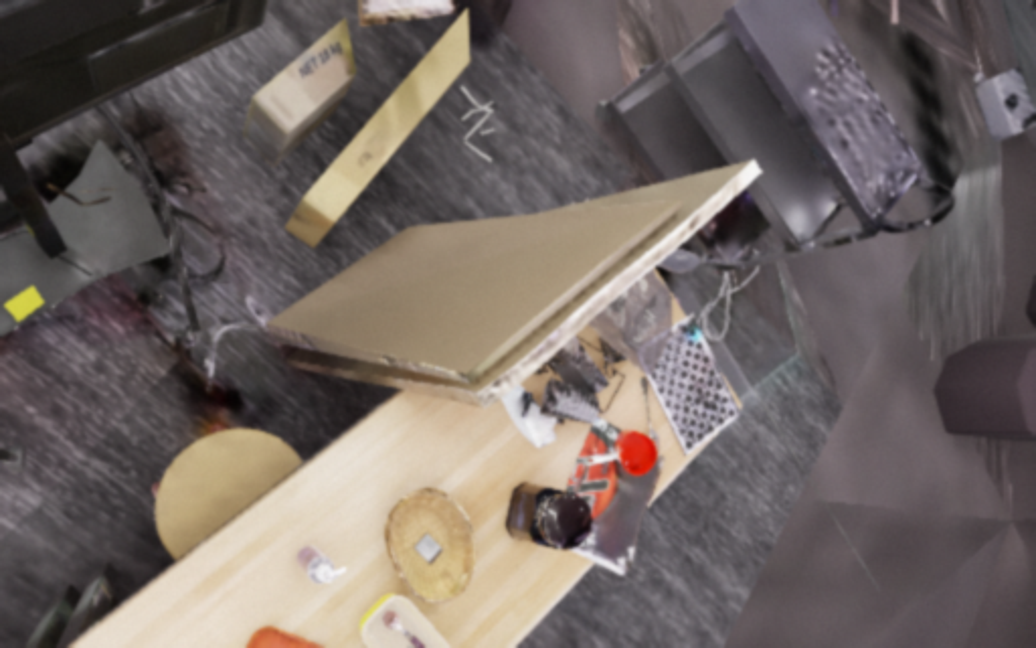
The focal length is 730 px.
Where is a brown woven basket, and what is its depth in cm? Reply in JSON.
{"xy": [423, 503], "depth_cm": 150.4}
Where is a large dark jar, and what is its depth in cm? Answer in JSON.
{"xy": [547, 509], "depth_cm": 147.7}
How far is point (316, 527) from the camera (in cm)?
144.0
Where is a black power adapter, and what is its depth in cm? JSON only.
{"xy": [569, 397], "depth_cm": 164.7}
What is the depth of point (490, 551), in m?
1.590
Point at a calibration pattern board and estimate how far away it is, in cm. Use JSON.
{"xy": [711, 403], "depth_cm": 189.3}
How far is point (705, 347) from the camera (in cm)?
190.9
